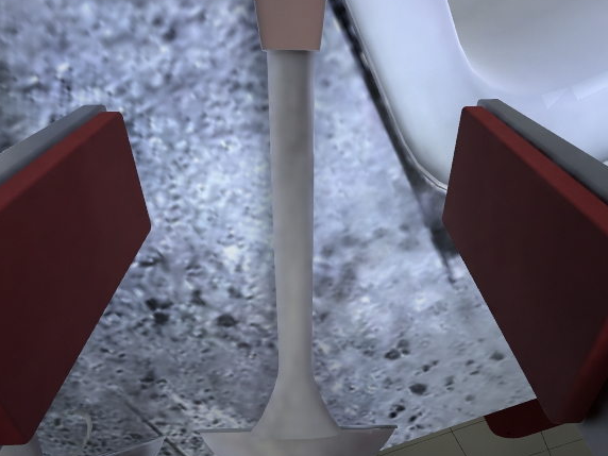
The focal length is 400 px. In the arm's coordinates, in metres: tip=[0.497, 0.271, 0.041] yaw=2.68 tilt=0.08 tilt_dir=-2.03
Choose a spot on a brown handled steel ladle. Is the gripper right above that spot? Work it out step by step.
Brown handled steel ladle: at (301, 455)
Going straight down, the gripper lands at: (299, 109)
Gap right in the image ≈ -0.003 m
Gap up in the image ≈ -0.122 m
Image right, in the arm's axes = (cos(yaw), sin(yaw)) = (cos(2.68), sin(2.68)) = (-0.895, 0.445)
Image up, in the arm's axes = (-sin(yaw), cos(yaw)) = (-0.445, -0.895)
Move = gap right × image right + gap up × image up = -0.003 × (-0.895, 0.445) + (-0.122) × (-0.445, -0.895) = (0.057, 0.108) m
Target = tip + move = (0.497, 0.271) + (0.057, 0.108) = (0.554, 0.379) m
Distance to move = √(0.057² + 0.108²) = 0.122 m
Lined up (within 0.02 m)? 0.122 ≥ 0.02, so no
